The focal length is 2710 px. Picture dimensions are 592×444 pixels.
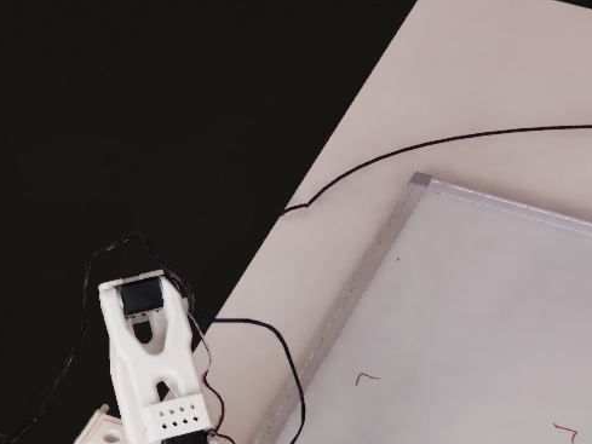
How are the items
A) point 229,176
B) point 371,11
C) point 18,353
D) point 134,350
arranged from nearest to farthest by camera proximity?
point 134,350, point 18,353, point 229,176, point 371,11

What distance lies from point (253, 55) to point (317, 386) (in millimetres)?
1561

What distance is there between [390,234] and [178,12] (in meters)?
1.50

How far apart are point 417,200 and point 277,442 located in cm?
32.4

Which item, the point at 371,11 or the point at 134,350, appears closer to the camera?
the point at 134,350

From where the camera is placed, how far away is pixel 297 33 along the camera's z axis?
3874mm

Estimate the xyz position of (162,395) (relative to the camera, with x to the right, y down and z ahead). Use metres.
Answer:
(-0.165, 0.214, 3.355)

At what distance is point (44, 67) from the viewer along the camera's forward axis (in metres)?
3.83

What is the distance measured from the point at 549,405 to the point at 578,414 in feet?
0.09

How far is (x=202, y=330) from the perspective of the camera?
3436 mm

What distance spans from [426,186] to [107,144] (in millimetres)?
1255

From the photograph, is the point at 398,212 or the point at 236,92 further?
the point at 236,92

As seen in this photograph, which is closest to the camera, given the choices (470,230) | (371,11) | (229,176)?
(470,230)

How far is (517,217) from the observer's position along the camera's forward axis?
8.136ft

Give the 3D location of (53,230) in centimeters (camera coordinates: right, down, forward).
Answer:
(-31.9, 1.1, 357.9)

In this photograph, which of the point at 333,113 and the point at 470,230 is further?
the point at 333,113

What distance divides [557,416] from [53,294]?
4.297 feet

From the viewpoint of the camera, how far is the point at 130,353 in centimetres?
207.5

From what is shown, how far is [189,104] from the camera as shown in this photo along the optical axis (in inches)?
148.14

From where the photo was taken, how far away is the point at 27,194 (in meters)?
3.63

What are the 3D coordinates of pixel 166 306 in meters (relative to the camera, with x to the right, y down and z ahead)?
(-0.100, 0.065, 2.096)

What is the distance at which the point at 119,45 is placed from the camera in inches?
152.03

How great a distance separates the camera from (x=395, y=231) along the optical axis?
8.091 feet
